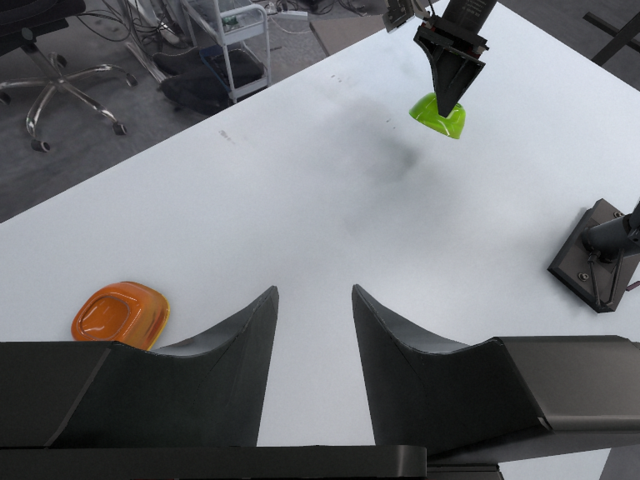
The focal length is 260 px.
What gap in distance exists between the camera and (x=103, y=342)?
35 millimetres

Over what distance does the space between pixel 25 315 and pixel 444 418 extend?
1.634 ft

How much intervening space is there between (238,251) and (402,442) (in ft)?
1.189

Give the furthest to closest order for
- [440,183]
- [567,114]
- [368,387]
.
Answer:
[567,114]
[440,183]
[368,387]

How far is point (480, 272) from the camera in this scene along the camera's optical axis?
43.7cm

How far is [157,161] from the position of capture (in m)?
0.442

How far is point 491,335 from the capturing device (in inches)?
15.67

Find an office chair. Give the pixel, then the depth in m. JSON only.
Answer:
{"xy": [32, 23], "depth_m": 0.939}

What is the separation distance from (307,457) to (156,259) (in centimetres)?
42.8

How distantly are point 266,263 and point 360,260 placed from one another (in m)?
0.149

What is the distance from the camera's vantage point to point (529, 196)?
1.685ft

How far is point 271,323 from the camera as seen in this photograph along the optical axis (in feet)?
0.421

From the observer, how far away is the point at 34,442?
0.027 metres

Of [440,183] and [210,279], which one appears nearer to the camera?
[210,279]

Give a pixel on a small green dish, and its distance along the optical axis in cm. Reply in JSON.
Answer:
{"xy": [422, 114], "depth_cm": 41.1}

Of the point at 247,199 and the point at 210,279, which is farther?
the point at 247,199

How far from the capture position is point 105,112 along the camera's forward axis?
1249 mm

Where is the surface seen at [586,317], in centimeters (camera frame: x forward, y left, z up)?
(42.9, -44.1, -12.9)

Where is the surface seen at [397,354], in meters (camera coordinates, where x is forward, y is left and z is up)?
(0.073, -0.022, -0.032)
